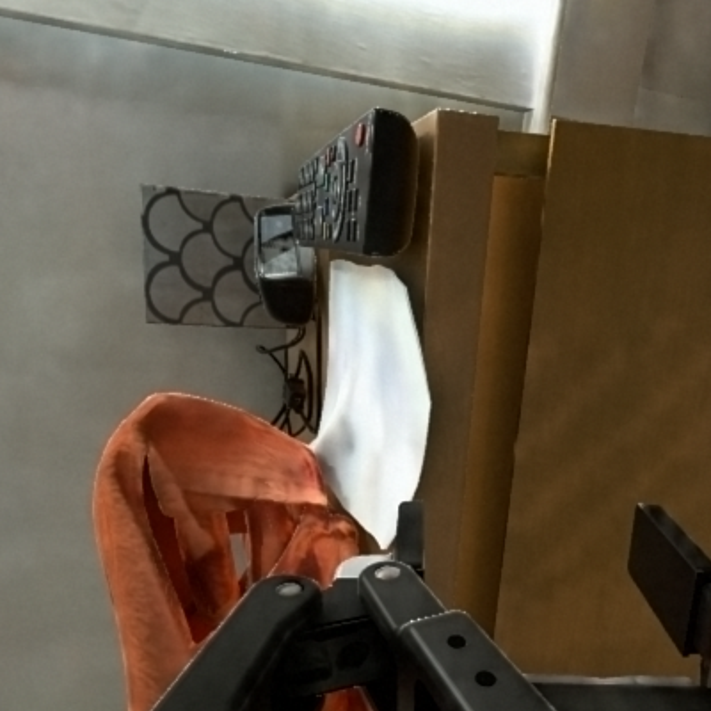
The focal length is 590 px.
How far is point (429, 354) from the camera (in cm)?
21.8
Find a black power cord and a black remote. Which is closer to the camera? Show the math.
Black power cord: pixel (292, 399), depth ≈ 50.9 cm
Black remote: pixel (354, 210), depth ≈ 21.2 cm
Comparison: 21.2 < 50.9
Answer: black remote
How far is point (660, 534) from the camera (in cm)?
14.5
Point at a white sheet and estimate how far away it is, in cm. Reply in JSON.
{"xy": [383, 379], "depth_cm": 26.5}
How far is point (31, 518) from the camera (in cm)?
65.8
